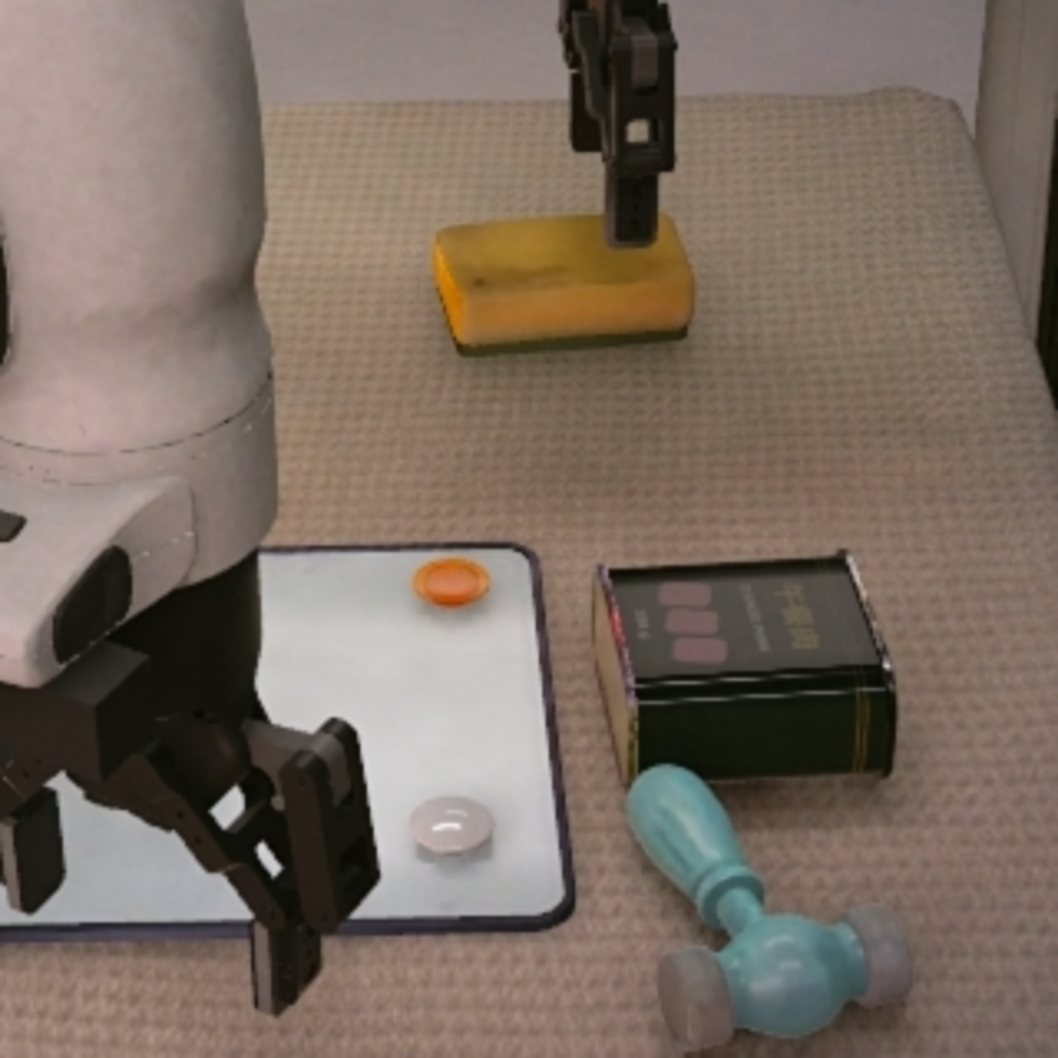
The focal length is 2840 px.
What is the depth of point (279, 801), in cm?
79.6
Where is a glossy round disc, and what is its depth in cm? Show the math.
Pixel: (444, 834)
Endpoints: (409, 826), (492, 826)
Apparent span = 492 - 409 = 83 px
Actual span ≈ 2.8 cm
Depth = focal length · actual span / apparent span = 2840 · 2.8 / 83 = 95.8 cm
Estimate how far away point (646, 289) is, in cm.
124.0
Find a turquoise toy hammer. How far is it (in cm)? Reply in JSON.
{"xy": [791, 980], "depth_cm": 87.6}
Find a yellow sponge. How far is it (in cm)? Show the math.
Pixel: (517, 299)
Endpoints: (440, 292), (694, 274)
Apparent span = √((694 - 440)² + (292 - 274)²) = 255 px
Actual span ≈ 11.2 cm
Depth = focal length · actual span / apparent span = 2840 · 11.2 / 255 = 124.7 cm
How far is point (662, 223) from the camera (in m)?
1.284
